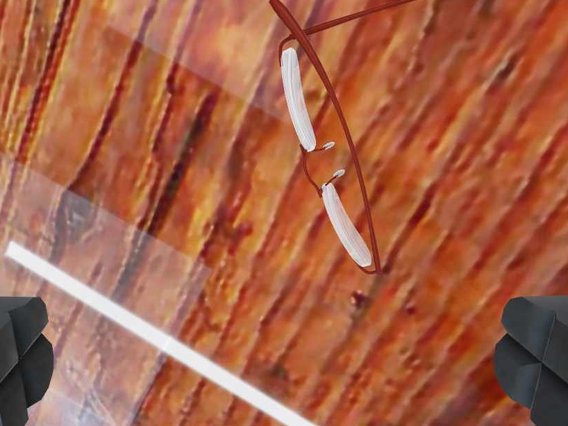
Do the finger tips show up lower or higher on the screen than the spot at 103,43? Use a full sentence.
The finger tips are lower in the image.
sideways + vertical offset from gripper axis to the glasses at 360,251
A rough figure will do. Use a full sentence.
The sideways and vertical offset from the gripper's axis to the glasses at 360,251 is 6 centimeters to the right and 4 centimeters down.
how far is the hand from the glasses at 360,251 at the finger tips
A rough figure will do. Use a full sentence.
The distance separating the glasses from the fingertips is 16 centimeters.
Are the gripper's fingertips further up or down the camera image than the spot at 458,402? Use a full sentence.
The gripper's fingertips are further up in the camera image.
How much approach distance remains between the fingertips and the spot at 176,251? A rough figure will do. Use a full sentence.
The approach depth from the fingertips to the spot at 176,251 is about 19 centimeters.
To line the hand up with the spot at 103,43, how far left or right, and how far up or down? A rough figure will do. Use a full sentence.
The end effector points straight at the spot at 103,43 after shifting 8 centimeters to the left and 7 centimeters up.
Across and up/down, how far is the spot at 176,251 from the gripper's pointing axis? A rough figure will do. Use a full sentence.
To line the gripper up with the spot at 176,251 in its own frame, it should move 4 centimeters to the left and 5 centimeters down.
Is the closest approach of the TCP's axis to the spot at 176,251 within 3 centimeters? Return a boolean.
false
